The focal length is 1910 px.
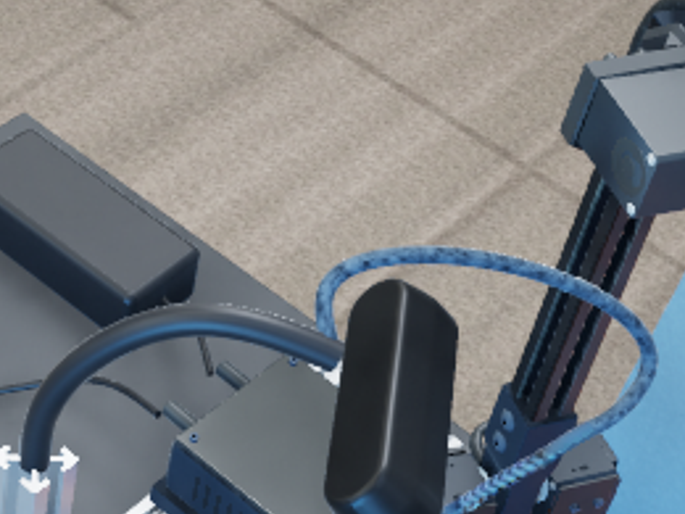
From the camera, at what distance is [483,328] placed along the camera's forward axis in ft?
7.006

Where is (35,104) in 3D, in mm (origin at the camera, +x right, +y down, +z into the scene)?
(-367, -183, 2261)

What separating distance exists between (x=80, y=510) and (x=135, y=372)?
0.100 m

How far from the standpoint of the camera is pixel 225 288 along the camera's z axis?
1108mm

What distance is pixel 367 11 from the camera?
2.507 m

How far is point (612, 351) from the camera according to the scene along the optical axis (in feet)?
7.042

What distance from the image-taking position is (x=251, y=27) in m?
2.439

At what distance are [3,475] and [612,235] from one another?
25.0 cm

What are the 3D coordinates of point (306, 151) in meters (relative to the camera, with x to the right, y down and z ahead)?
(-0.043, -0.127, 2.290)

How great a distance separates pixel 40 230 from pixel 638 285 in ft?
4.188

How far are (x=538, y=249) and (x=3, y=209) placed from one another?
1.246 m

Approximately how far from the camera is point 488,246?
7.318 feet

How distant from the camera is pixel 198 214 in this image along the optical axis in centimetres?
217.9

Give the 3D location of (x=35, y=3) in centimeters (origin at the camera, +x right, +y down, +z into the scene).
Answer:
(-39.0, -32.2, 239.5)

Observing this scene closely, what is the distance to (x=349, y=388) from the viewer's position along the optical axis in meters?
0.565

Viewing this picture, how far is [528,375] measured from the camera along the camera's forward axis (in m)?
0.790
